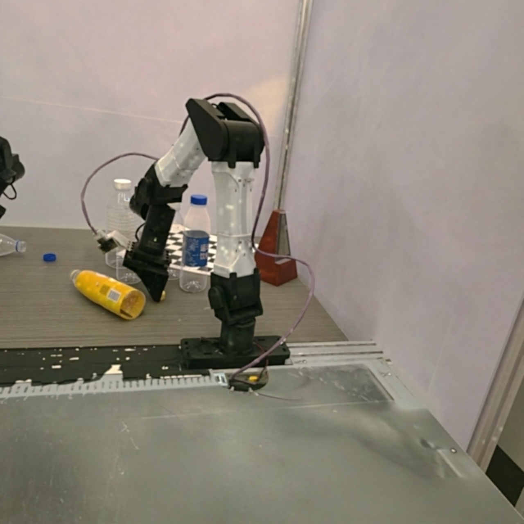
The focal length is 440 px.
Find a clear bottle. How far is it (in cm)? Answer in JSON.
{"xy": [195, 214], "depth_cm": 99.9}
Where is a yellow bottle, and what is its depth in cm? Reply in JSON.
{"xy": [115, 293], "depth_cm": 89.0}
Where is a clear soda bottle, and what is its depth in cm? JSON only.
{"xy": [5, 248], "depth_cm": 110.5}
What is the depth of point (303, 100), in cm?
138.1
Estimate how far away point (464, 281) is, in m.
0.686
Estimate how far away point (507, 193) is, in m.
0.611
